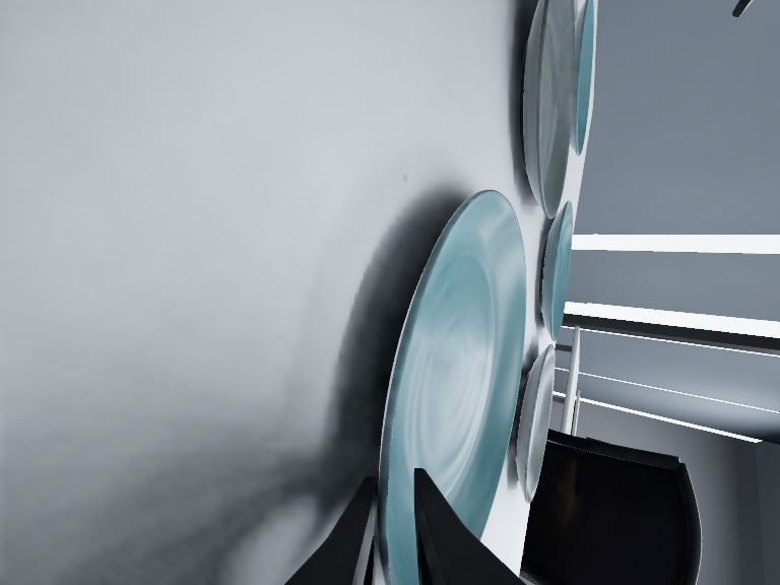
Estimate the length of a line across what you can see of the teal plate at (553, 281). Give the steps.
True size ≈ 14.9 cm
Opposite edges: (548, 333), (561, 209)
Size in pixels = √((561 − 548)² + (333 − 209)²) = 125 px
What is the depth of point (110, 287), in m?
0.049
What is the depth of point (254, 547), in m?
0.077
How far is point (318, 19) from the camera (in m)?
0.077
